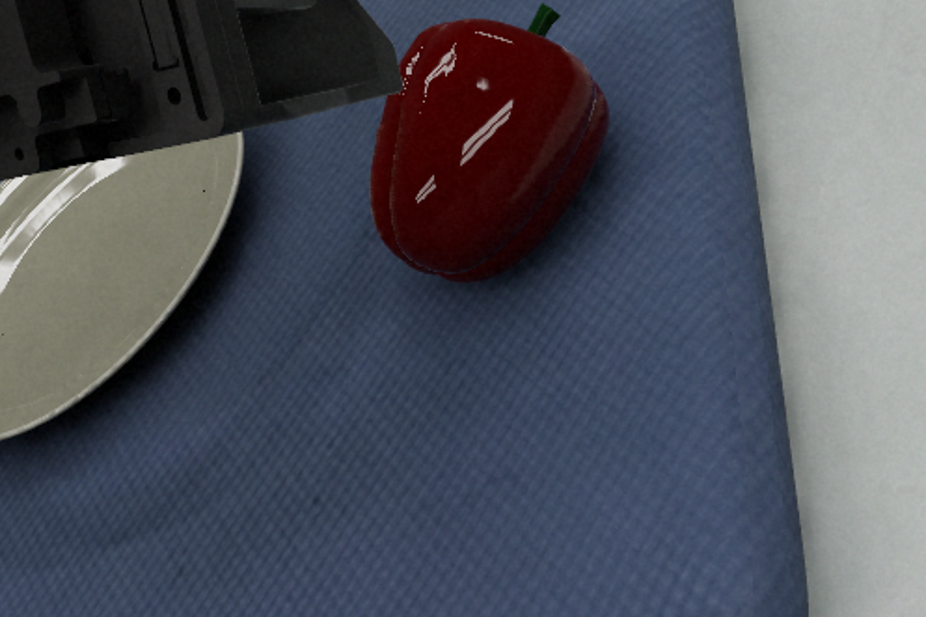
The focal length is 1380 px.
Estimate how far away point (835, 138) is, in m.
0.520
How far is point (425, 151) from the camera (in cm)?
45.4
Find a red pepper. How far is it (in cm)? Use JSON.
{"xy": [481, 157], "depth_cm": 45.0}
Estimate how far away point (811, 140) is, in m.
0.525
